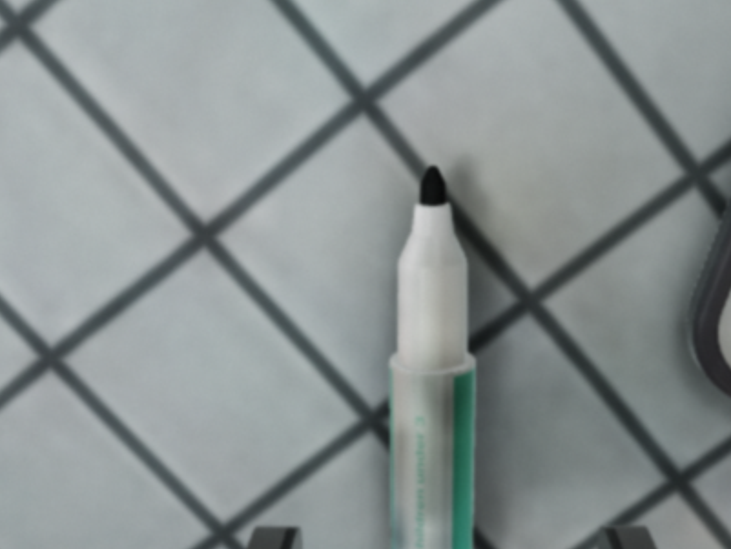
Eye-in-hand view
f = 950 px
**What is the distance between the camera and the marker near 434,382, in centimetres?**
16.3

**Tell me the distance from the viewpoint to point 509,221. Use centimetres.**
17.1

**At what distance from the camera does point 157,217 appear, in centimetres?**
17.4

